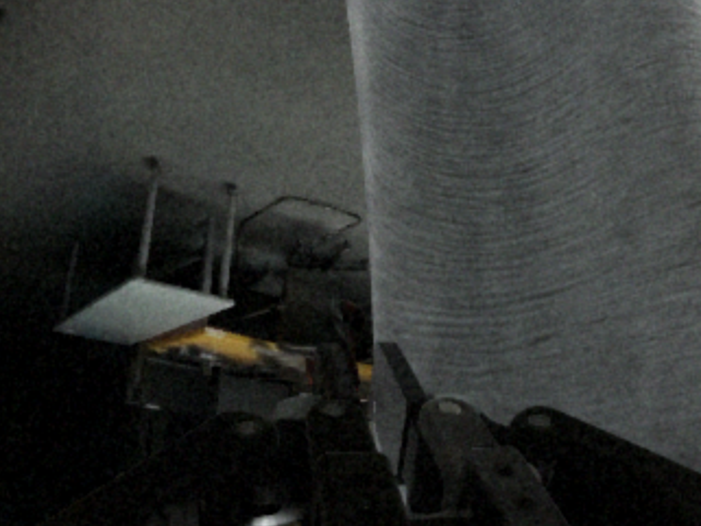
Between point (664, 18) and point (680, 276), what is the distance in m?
0.094

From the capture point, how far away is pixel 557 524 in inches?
3.43

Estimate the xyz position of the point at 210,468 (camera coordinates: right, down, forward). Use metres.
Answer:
(-0.023, 0.035, 0.104)

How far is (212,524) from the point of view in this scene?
122mm

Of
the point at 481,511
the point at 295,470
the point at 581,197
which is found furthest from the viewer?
the point at 581,197

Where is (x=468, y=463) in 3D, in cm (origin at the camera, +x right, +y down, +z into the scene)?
(2.0, 3.2, 10.3)

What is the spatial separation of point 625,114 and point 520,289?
7.3 centimetres

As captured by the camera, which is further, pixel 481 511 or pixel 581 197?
pixel 581 197

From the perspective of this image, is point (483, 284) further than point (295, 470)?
Yes

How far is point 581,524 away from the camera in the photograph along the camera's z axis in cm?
12.5

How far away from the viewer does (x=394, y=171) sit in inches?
9.14

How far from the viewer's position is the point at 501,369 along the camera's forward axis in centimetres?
22.9

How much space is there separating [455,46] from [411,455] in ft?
0.638

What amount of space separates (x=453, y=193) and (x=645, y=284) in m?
0.084

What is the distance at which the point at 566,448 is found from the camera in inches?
4.67

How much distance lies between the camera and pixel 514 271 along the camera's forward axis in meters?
0.239

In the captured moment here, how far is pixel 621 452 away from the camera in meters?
0.115

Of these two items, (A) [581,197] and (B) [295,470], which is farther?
(A) [581,197]

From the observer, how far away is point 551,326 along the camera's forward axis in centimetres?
22.5

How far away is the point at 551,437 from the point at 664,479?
0.024 meters

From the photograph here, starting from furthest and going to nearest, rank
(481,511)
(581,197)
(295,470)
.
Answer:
(581,197)
(295,470)
(481,511)

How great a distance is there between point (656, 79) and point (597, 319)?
0.084m

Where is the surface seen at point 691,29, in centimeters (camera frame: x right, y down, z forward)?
(12.5, -8.3, 20.5)
